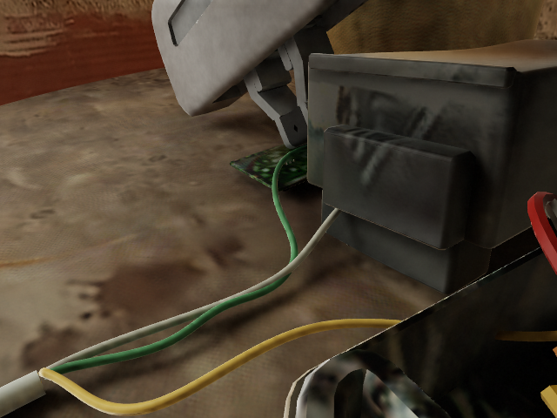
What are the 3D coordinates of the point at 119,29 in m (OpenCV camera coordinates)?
(-0.199, -0.226, 0.578)

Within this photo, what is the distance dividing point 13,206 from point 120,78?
25.9 centimetres

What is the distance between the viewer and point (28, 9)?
1.696 ft

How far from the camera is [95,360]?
12.6 cm

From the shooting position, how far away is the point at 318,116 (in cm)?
17.5

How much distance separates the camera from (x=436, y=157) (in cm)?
12.8

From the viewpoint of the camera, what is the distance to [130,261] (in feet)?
0.581

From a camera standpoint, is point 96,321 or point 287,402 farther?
point 96,321

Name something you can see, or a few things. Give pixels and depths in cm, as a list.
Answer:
- black box [473,126]: 12.8 cm
- white power cord [14,394]: 11.7 cm

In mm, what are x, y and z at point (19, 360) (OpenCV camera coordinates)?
(-76, 45, 135)

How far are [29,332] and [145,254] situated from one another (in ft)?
0.160

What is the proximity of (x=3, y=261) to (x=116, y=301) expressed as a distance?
5.9 cm

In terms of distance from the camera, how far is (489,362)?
114 mm

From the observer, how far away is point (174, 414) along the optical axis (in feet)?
0.385

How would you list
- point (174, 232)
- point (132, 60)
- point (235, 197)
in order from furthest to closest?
point (132, 60)
point (235, 197)
point (174, 232)

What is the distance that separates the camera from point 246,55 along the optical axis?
23.0 cm

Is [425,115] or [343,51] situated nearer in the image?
[425,115]

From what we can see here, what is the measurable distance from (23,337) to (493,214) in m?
0.147
